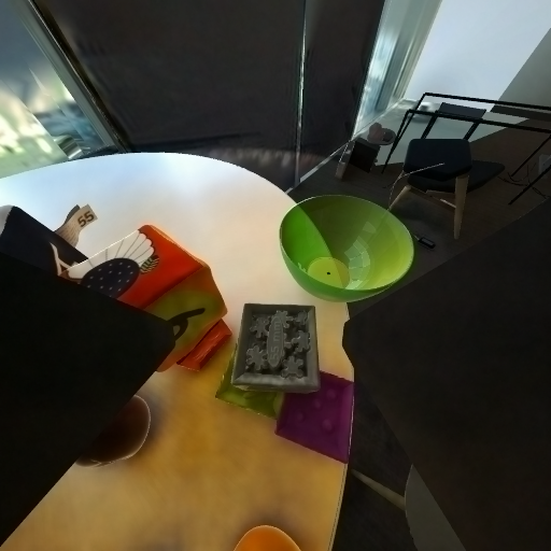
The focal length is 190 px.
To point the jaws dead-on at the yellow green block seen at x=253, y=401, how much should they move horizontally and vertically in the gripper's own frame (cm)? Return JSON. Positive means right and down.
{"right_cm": -1, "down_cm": 10}
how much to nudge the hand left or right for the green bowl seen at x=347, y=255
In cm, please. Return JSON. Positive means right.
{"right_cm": 12}
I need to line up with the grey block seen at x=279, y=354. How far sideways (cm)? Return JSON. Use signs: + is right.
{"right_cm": 1}
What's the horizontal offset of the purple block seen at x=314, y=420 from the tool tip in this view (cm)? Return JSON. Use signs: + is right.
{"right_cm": 4}
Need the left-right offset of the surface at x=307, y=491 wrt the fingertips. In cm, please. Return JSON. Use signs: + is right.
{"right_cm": 4}
